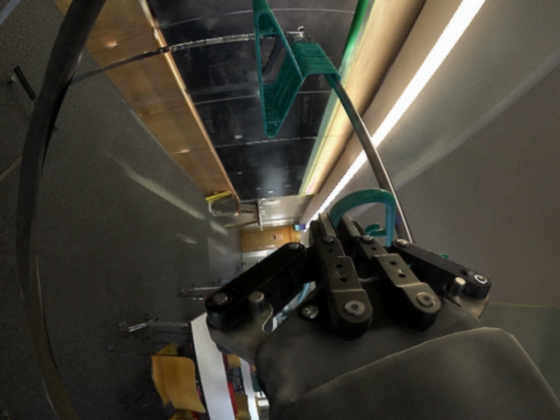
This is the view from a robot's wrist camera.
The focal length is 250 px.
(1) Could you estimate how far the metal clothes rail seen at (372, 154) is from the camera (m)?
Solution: approximately 0.454 meters
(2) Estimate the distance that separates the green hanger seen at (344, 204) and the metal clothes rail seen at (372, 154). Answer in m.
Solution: approximately 0.363 meters
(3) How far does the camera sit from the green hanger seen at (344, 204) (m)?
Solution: approximately 0.139 meters
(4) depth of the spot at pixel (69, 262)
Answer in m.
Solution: approximately 1.179 meters
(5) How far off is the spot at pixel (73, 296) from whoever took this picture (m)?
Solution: approximately 1.153 meters
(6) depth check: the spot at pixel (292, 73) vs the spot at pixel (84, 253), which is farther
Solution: the spot at pixel (84, 253)
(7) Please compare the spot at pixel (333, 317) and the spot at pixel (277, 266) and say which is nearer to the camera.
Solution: the spot at pixel (333, 317)
